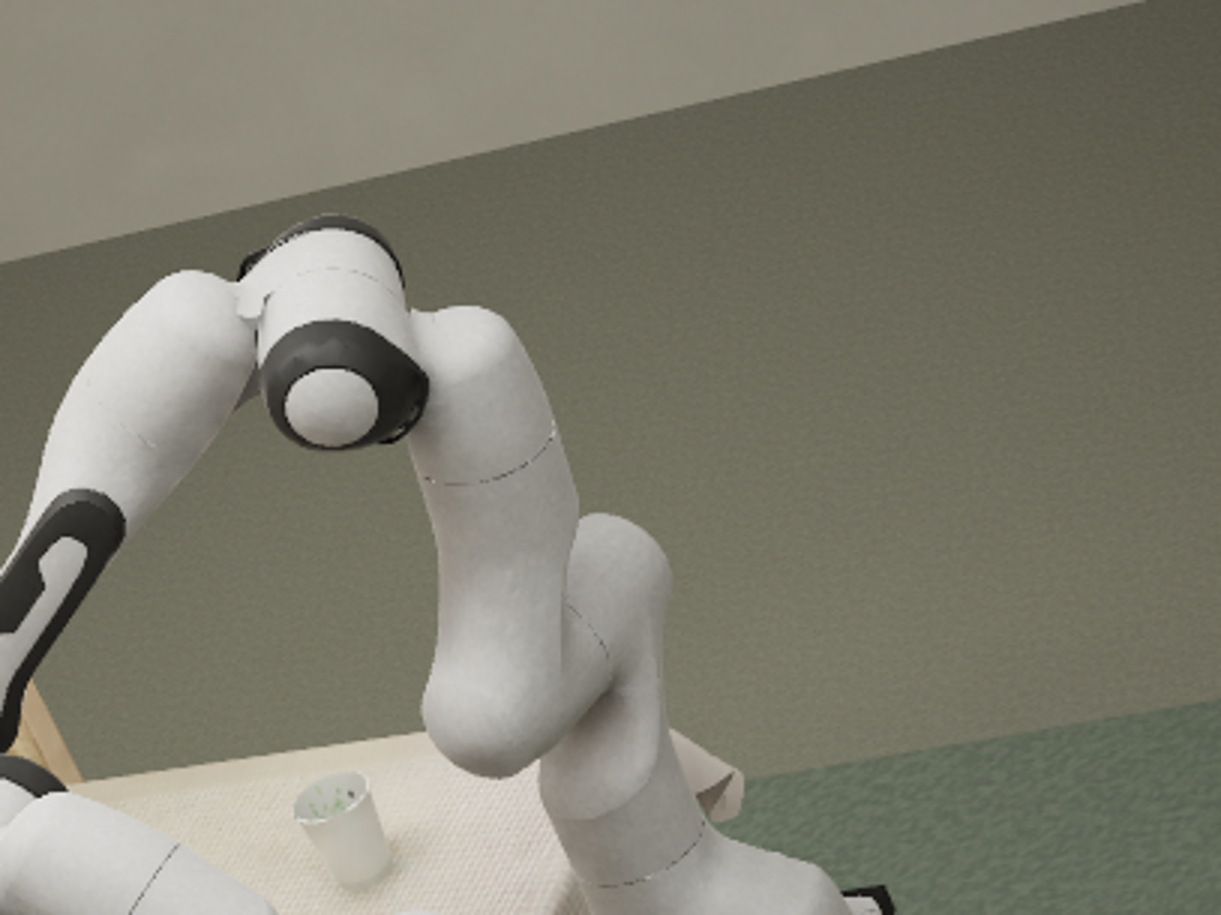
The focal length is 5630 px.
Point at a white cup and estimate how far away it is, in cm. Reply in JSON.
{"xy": [322, 805], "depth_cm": 483.3}
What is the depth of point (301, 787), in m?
5.005
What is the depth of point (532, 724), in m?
4.218
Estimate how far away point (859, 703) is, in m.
6.156
